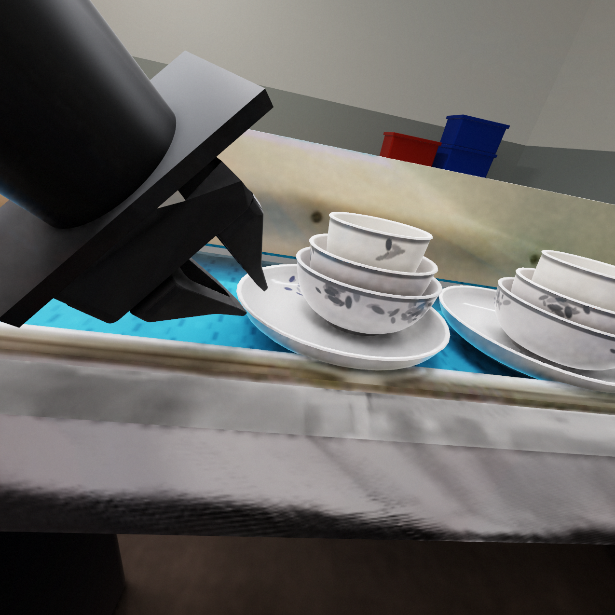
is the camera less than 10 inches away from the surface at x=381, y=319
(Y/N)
Y

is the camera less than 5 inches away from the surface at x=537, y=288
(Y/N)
N

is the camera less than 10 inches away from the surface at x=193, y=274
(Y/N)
Y

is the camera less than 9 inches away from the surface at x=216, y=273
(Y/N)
N

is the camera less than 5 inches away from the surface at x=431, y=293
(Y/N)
N

